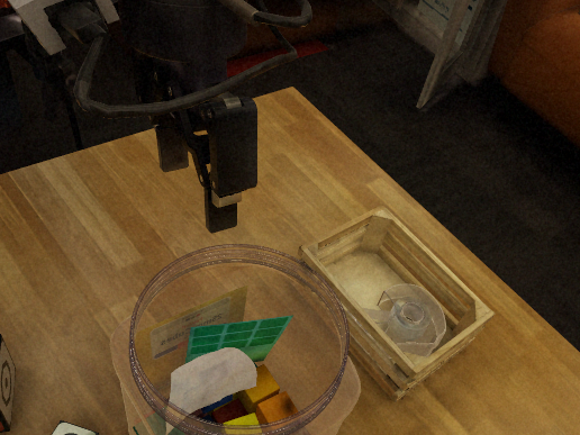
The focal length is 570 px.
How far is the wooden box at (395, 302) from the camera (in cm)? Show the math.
Actual size ≈ 16.4 cm
Opposite edges: (332, 230), (447, 361)
Size in the image = sqrt((447 - 332)^2 + (361 - 230)^2) = 174 px
Depth = focal length * actual size / size in the image = 570 * 16.4 / 174 = 53.7 cm
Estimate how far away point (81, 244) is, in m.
0.54
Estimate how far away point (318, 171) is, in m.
0.68
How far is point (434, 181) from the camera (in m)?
1.85
